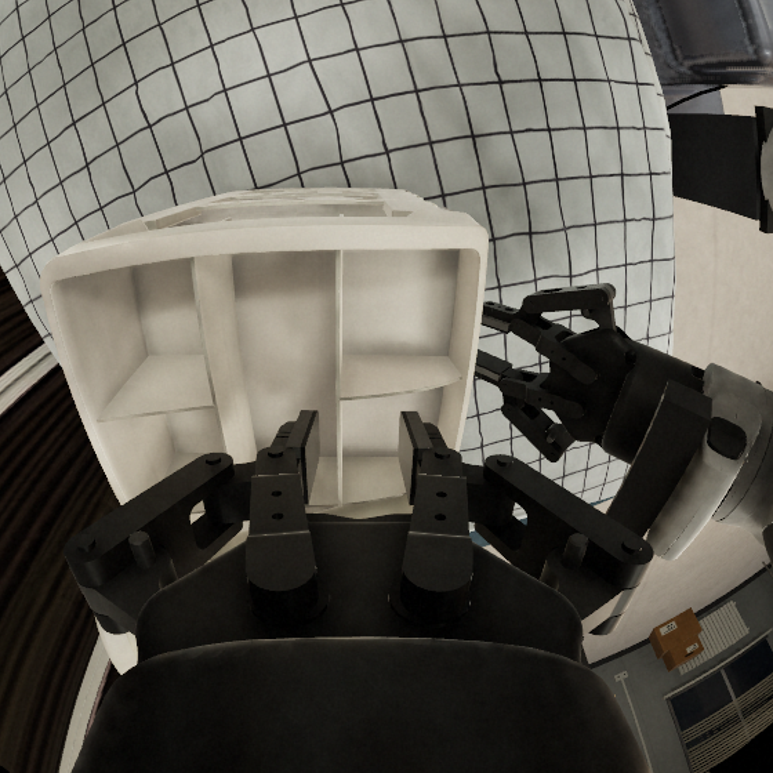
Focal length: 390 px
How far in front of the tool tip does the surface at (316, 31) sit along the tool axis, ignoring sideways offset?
161 mm.

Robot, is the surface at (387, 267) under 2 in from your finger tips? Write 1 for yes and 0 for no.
0

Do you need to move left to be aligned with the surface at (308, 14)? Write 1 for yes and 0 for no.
1

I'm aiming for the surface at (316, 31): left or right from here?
Left.

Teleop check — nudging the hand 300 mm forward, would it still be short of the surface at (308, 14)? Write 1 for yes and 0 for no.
0

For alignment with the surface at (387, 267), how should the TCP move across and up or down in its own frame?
Right by 12 mm / up by 67 mm.

